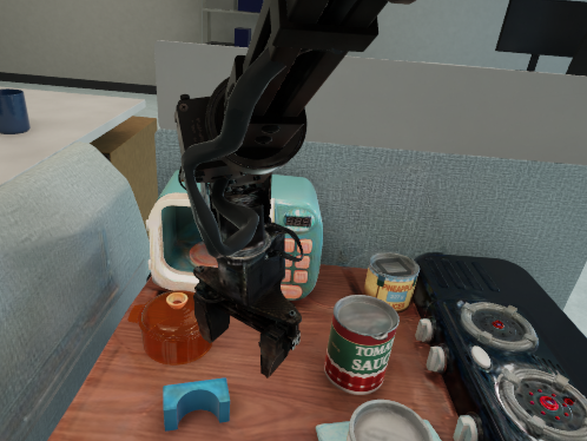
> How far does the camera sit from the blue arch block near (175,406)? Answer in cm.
39.0 cm, roughly.
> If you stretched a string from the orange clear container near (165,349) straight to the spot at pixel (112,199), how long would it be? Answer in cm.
Roughly 34.2 cm.
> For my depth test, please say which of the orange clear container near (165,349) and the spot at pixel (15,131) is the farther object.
The spot at pixel (15,131) is the more distant one.
